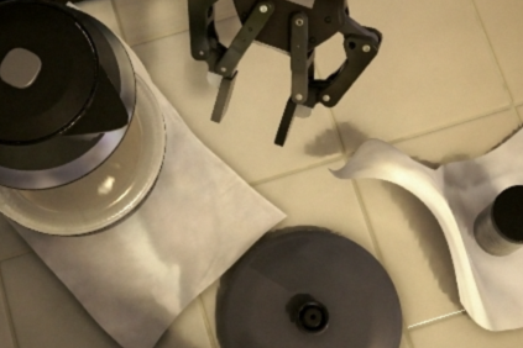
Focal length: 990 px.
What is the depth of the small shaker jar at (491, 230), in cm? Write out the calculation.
True size ≈ 4.3 cm
Edges: (479, 213), (509, 255)
Size in pixels = √((509 − 479)² + (255 − 213)²) = 52 px
Distance from the camera = focal length × true size ÷ size in pixels = 990 × 4.3 ÷ 52 = 81.9 cm
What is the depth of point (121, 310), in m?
0.811
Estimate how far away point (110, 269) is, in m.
0.823
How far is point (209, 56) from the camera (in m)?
0.698
